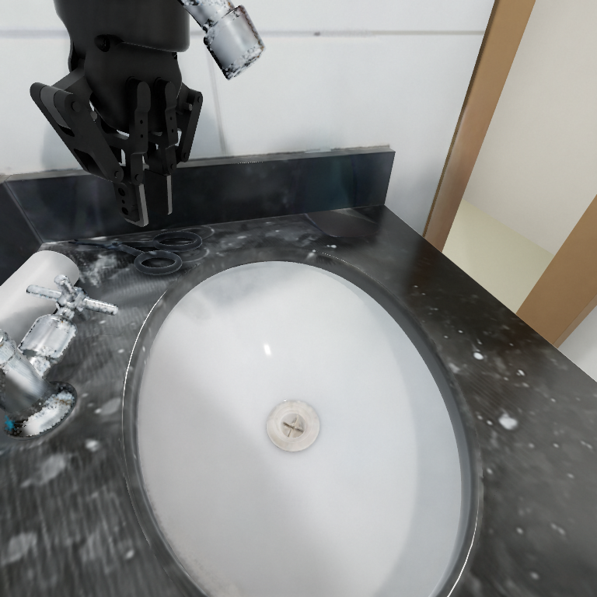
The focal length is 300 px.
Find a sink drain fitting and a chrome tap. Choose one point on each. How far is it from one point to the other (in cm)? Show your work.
Sink drain fitting: pixel (292, 434), depth ≈ 36.9 cm
Chrome tap: pixel (56, 399), depth ≈ 19.6 cm
Gap across the image ≈ 18.0 cm
Depth gap = 36.9 - 19.6 = 17.3 cm
Distance = √(gap across the image² + depth gap²) = √(18.0² + 17.3²) = 25.0 cm
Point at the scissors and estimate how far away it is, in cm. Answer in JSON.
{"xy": [148, 270], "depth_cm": 31.1}
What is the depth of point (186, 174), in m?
0.356
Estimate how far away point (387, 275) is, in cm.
32.2
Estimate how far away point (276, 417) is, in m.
0.329
